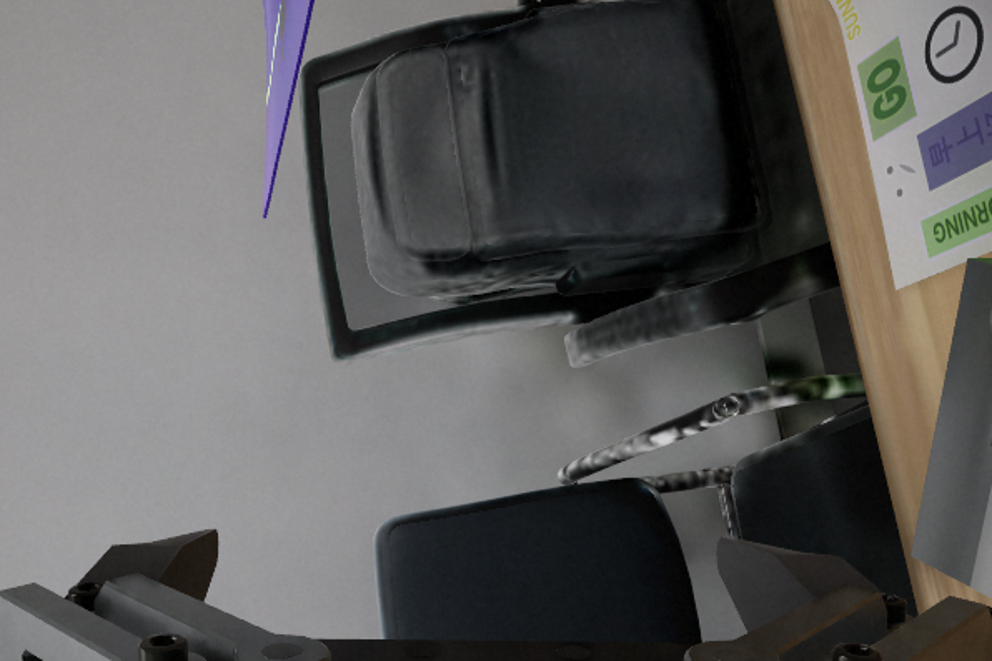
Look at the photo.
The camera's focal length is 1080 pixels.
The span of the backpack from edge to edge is 0.45 metres.
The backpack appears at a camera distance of 1.24 metres.
